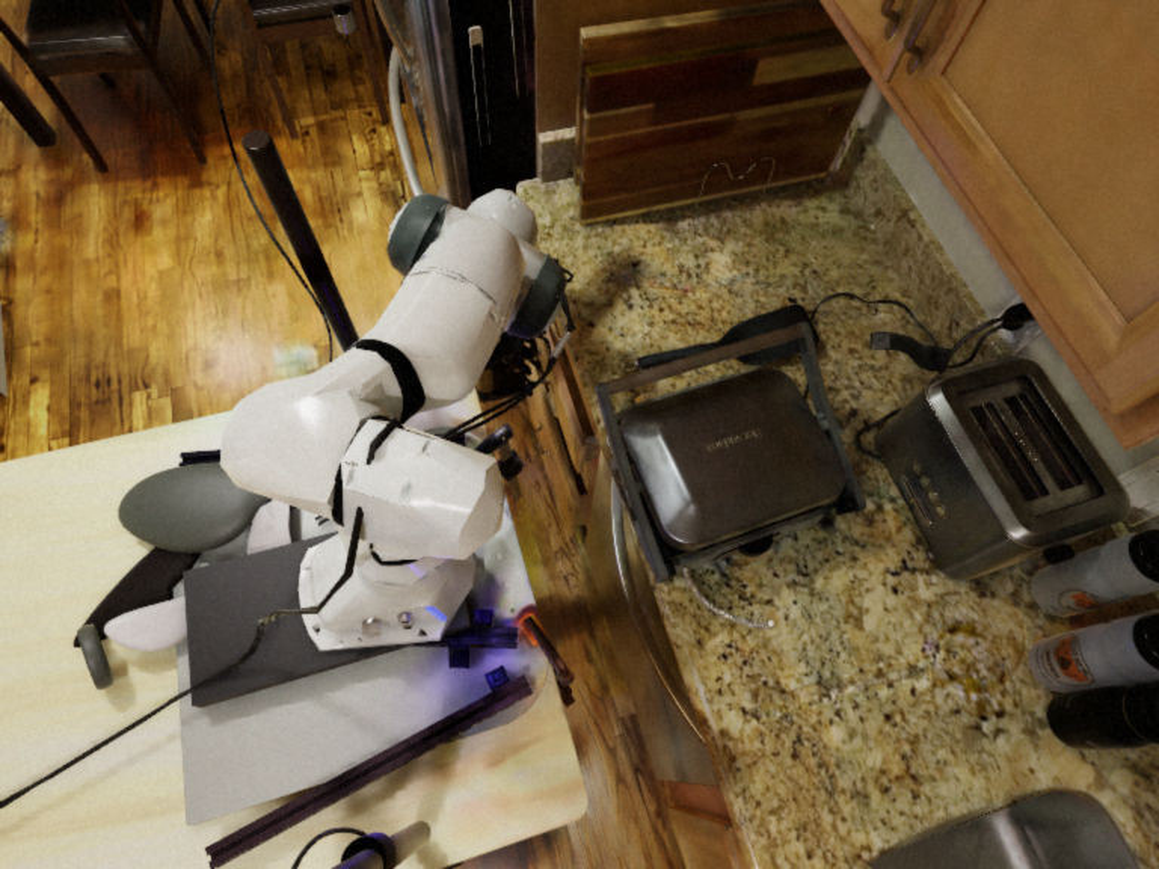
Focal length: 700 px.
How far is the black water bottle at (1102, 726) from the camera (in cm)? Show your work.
Physical span ~ 7.8 cm
Endpoints: (1099, 688), (1104, 749)
Span in pixels = sqrt((1104 - 1099)**2 + (749 - 688)**2) = 61 px
Distance from the camera = focal length * physical span / span in pixels = 700 * 7.8 / 61 = 89.5 cm
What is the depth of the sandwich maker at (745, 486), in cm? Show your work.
Physical span ~ 33.2 cm
Endpoints: (631, 523), (846, 455)
Span in pixels = sqrt((846 - 631)**2 + (523 - 455)**2) = 225 px
Distance from the camera = focal length * physical span / span in pixels = 700 * 33.2 / 225 = 103.3 cm
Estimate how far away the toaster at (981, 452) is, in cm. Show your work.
Physical span ~ 29.1 cm
Endpoints: (932, 378), (1056, 563)
Span in pixels = sqrt((1056 - 932)**2 + (563 - 378)**2) = 223 px
Distance from the camera = focal length * physical span / span in pixels = 700 * 29.1 / 223 = 91.3 cm
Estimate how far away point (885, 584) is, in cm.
104.4
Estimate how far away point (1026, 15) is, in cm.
60.3
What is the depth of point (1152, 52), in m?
0.514
